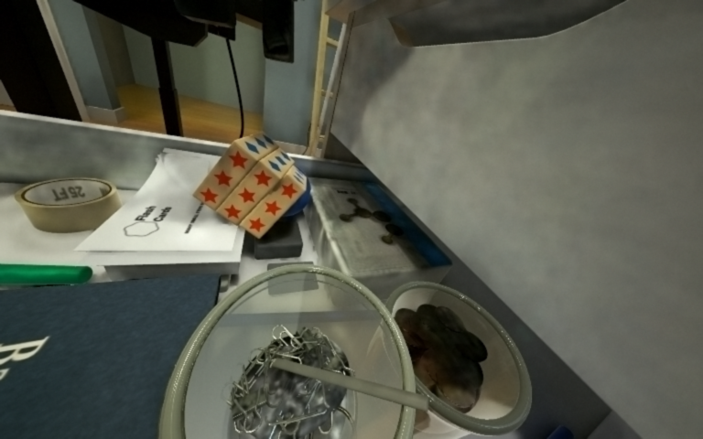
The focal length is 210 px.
camera to the surface at column 50, row 272 distance pls
A: 0.121 meters
B: 0.209 meters
C: 0.359 meters
A
From where this photo was taken, how far away is the surface at column 575, row 308?
A: 0.061 meters
B: 0.037 meters
A
Answer this for the image: the surface at column 446, row 155 closer to the camera than the white rectangular pack at column 160, row 203?
A: No
B: Yes
B
